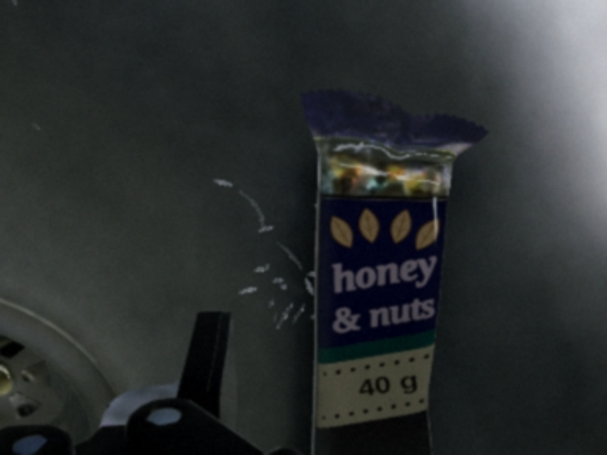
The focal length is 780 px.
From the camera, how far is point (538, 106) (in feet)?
0.66

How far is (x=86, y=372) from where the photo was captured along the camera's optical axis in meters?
0.23

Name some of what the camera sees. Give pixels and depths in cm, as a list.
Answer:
- candy bar (386, 182): 19.1 cm

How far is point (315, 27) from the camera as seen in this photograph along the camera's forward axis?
0.634 ft

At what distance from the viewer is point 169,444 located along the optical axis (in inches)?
4.16

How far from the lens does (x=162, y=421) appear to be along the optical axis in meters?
0.11

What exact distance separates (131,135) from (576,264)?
126 millimetres

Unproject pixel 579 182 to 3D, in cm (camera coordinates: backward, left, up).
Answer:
(-21.0, -7.3, 1.2)

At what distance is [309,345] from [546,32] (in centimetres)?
10.7

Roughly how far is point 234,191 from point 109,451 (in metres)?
0.11

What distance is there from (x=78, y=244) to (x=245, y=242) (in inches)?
1.85

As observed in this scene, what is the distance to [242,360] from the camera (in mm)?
232

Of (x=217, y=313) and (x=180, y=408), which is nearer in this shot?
(x=180, y=408)

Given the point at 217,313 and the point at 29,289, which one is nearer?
the point at 217,313

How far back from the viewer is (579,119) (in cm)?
20.3

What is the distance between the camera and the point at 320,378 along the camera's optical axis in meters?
0.21

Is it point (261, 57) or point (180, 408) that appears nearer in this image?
point (180, 408)

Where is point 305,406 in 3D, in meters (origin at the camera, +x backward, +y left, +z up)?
(-0.238, -0.001, -0.055)
